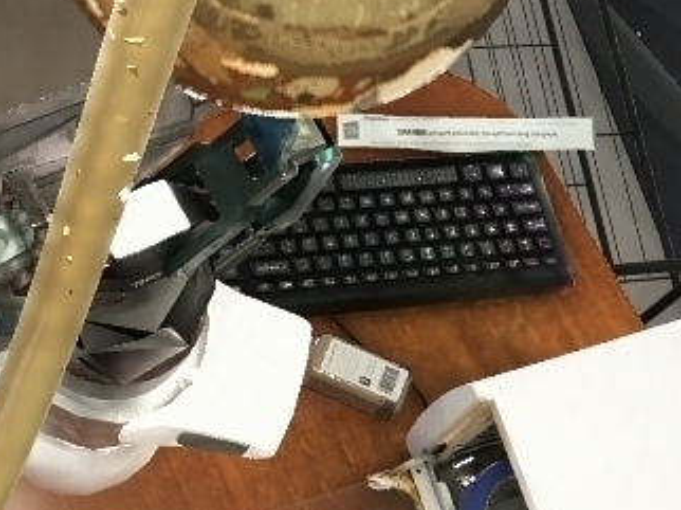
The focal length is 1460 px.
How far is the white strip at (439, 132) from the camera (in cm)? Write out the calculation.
Actual span ≈ 25.4 cm
Opposite edges: (338, 131), (596, 136)
Apparent span = √((596 - 338)² + (136 - 131)²) = 258 px
Depth = focal length · actual span / apparent span = 1460 · 25.4 / 258 = 143.7 cm
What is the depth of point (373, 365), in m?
1.219
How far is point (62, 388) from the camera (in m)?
0.605
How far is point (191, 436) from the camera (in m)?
0.623
